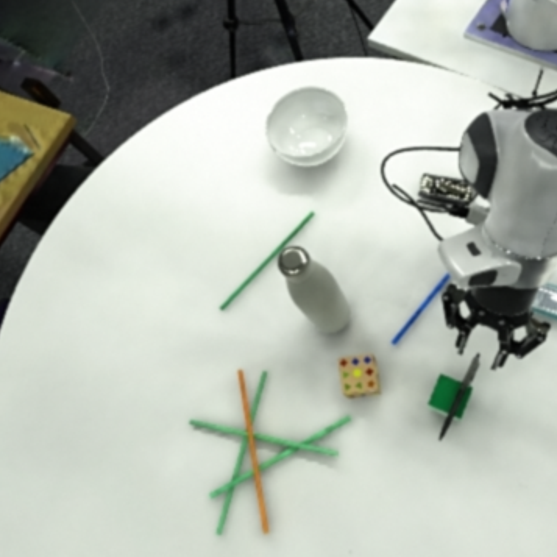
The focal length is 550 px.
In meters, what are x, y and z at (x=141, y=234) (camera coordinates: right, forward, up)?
(-0.269, 1.098, 0.089)

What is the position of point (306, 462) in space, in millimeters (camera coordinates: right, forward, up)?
(45, 861, -281)

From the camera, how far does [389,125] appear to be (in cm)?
101.9

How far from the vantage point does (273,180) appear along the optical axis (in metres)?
1.05

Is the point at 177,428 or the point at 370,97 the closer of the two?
the point at 177,428

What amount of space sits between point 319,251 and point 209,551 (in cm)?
50.5

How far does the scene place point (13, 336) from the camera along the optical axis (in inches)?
43.41

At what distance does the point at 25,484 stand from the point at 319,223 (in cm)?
68.1

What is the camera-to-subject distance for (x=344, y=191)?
1.00m

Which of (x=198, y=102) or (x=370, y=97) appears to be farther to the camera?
(x=198, y=102)

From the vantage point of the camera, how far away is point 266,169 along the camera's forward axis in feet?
3.50

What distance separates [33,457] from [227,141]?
0.69 meters

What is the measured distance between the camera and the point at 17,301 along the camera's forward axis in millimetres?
1128

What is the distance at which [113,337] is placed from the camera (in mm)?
1036

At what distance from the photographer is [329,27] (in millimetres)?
2094

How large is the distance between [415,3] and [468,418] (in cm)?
82.5

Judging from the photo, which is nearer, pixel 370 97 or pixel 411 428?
pixel 411 428
